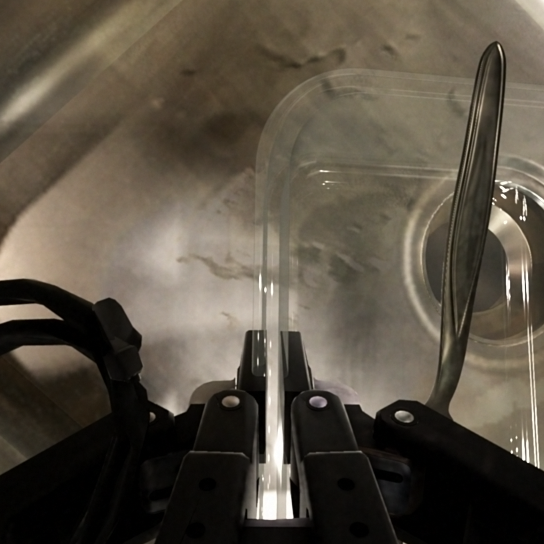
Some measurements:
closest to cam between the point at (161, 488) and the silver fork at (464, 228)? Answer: the point at (161, 488)
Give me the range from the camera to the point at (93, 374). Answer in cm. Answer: 21.7 cm
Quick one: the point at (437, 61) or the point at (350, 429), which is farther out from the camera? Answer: the point at (437, 61)
